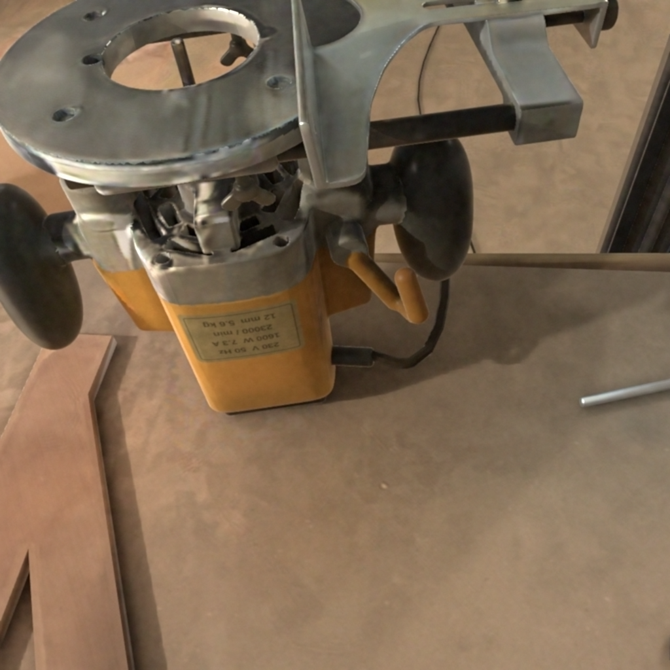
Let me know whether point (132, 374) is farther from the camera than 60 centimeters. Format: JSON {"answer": false}
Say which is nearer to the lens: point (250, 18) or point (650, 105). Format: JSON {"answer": "point (250, 18)"}
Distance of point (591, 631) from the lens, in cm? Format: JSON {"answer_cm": 34.4}
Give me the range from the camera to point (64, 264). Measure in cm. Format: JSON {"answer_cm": 34.4}
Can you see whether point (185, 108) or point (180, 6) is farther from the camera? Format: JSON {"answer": "point (180, 6)"}
